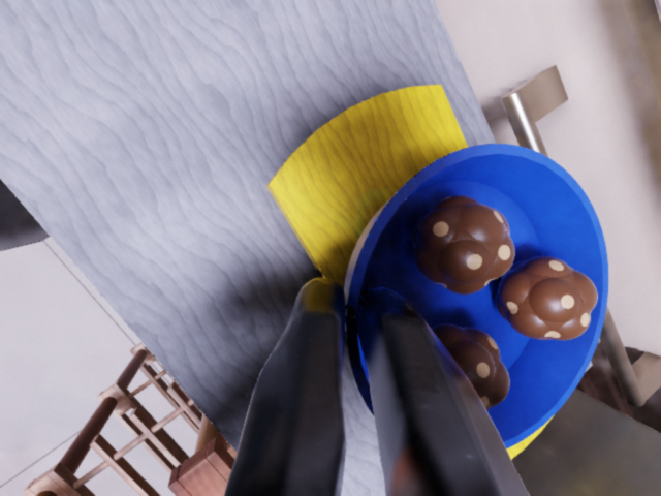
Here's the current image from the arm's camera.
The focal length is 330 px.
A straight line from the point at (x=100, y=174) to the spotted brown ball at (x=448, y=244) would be 12.4 cm long.
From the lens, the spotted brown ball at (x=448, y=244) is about 9.4 cm away.
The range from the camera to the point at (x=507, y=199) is 12.8 cm.
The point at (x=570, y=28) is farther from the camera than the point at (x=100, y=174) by 2.2 cm.
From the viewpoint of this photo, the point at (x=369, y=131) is 13.6 cm away.
